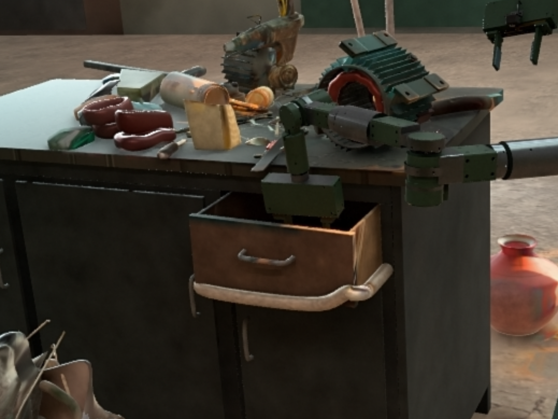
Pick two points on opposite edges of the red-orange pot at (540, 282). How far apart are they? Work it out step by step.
Physical size ≈ 34.2 cm
Opposite edges: (527, 236), (527, 334)
Size in pixels = 334 - 236 = 98 px
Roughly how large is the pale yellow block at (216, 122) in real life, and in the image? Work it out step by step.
Physical size ≈ 10.6 cm
Opposite edges: (189, 128), (235, 118)
Size in pixels = √((235 - 189)² + (128 - 118)²) = 47 px
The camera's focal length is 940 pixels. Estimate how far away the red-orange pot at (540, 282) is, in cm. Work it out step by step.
Depth = focal length · physical size / size in pixels = 940 · 34.2 / 98 = 328.0 cm
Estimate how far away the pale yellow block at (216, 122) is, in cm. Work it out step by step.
Depth = focal length · physical size / size in pixels = 940 · 10.6 / 47 = 212.0 cm
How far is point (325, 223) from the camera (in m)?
1.862
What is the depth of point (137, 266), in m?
2.239
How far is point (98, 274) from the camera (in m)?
2.301
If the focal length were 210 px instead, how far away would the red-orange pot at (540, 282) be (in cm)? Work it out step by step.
Depth = focal length · physical size / size in pixels = 210 · 34.2 / 98 = 73.3 cm
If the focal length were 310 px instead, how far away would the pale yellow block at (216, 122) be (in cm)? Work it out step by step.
Depth = focal length · physical size / size in pixels = 310 · 10.6 / 47 = 69.9 cm
